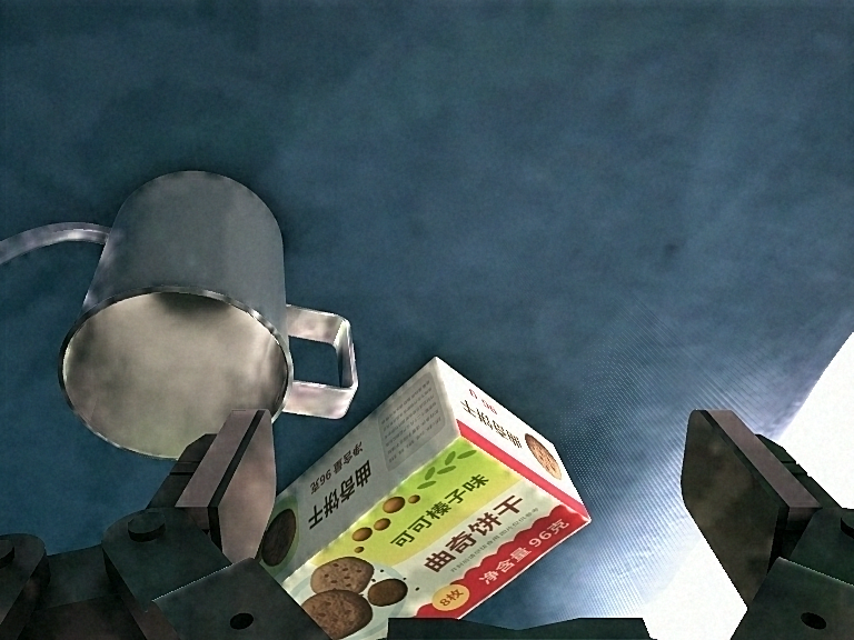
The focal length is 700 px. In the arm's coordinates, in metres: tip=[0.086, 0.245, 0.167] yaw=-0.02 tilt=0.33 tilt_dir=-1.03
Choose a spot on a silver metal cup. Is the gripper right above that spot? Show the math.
Silver metal cup: at (158, 298)
Where the gripper would land: (384, 168)
Offset right in the image ≈ -0.094 m
Offset up in the image ≈ -0.047 m
Image right, in the arm's axes = (cos(yaw), sin(yaw)) = (cos(-0.02), sin(-0.02)) = (1.000, -0.020)
Image up, in the arm's axes = (-sin(yaw), cos(yaw)) = (0.020, 1.000)
Move = offset right · image right + offset up · image up = -0.094 · (1.000, -0.020) + (-0.047) · (0.020, 1.000) = (-0.095, -0.045) m
New position = tip + move = (0.086, 0.245) + (-0.095, -0.045) = (-0.009, 0.200) m
Distance to move = √((-0.095)² + (-0.045)²) = 0.105 m
Lined up (within 0.02 m)? 0.105 ≥ 0.02, so no
